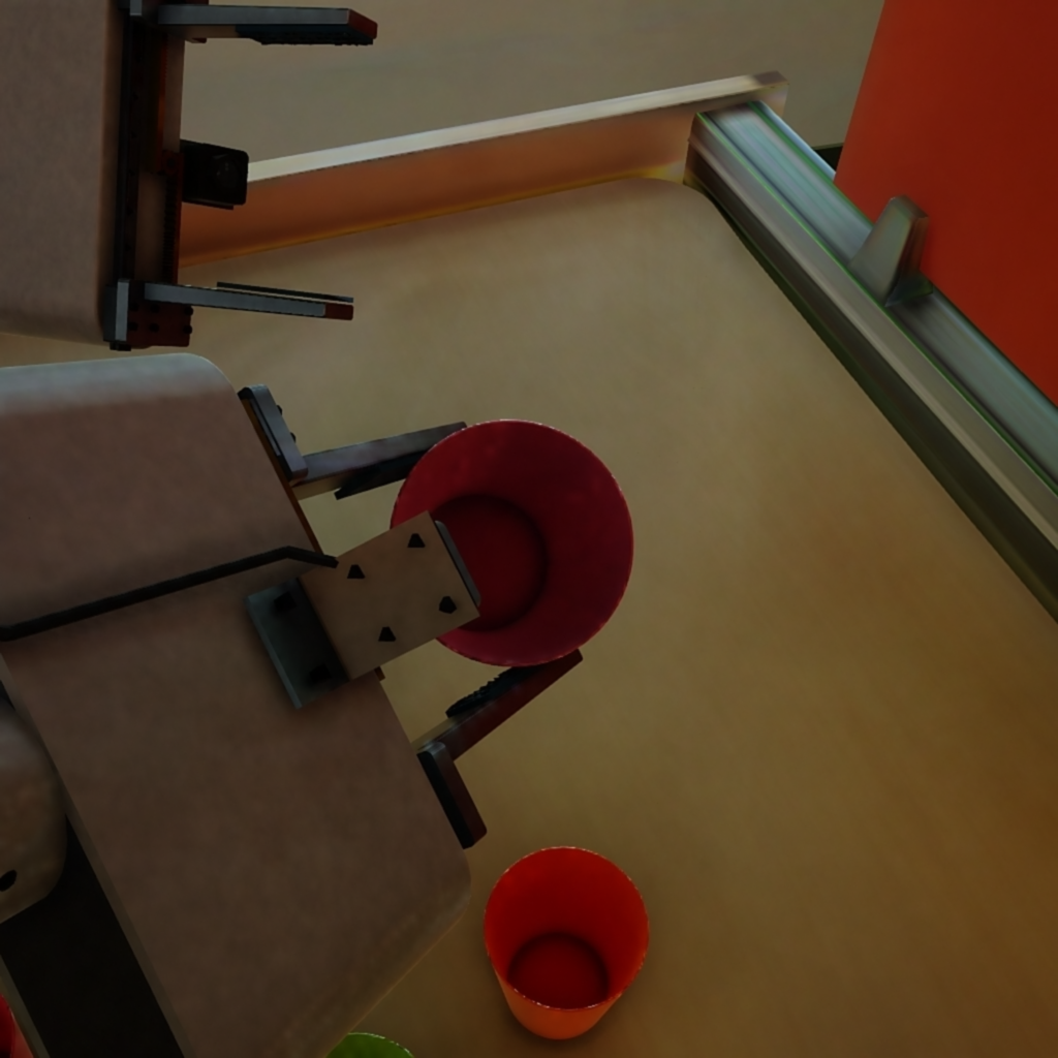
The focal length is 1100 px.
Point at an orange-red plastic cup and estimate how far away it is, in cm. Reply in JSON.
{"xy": [582, 963], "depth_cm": 57.2}
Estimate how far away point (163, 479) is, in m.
0.24
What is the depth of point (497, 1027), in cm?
55.2
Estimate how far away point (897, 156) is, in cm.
83.7
